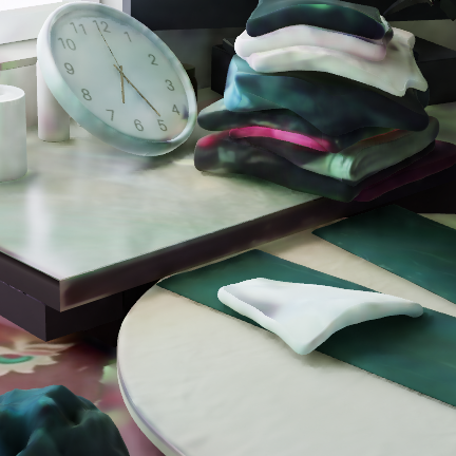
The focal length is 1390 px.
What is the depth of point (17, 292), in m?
1.927
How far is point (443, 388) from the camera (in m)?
1.687
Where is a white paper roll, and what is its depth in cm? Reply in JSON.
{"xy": [4, 127], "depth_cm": 216.7}
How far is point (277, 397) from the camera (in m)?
1.667
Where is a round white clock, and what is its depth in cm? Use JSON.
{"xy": [101, 50], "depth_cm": 237.8}
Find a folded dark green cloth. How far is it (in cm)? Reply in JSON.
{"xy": [344, 15], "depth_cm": 209.5}
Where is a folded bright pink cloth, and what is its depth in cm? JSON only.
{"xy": [271, 133], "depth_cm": 215.8}
